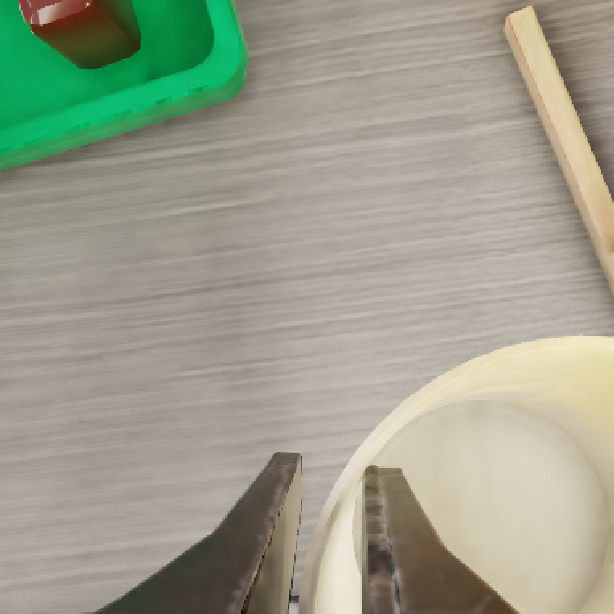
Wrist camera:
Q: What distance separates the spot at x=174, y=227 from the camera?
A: 49.4 centimetres
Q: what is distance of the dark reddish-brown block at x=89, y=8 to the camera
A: 43.1 centimetres
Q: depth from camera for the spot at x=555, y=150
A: 46.0 centimetres
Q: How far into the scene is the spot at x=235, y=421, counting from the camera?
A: 48.5 centimetres
